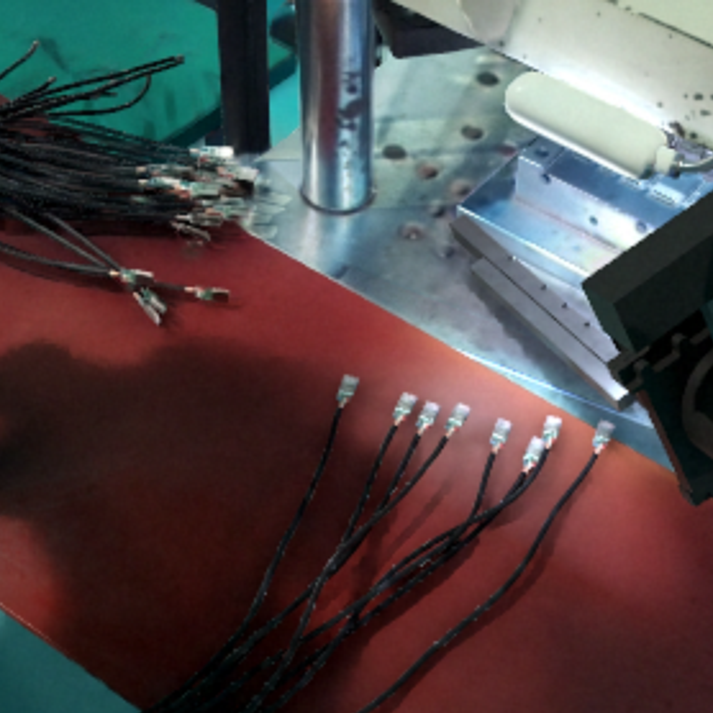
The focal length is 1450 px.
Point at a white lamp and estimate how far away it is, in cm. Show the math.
Location: (539, 101)
Edges: (582, 156), (607, 102)
Apparent size = √((607 - 582)² + (156 - 102)²) = 60 px
Physical size ≈ 2.7 cm
Distance = focal length × physical size / apparent size = 1450 × 2.7 / 60 = 65.3 cm
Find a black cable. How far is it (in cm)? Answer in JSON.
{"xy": [498, 437], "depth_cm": 76.2}
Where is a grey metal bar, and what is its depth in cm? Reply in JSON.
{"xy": [562, 339], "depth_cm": 77.7}
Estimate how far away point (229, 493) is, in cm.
72.8
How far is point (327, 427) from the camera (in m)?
0.76
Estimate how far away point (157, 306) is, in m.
0.80
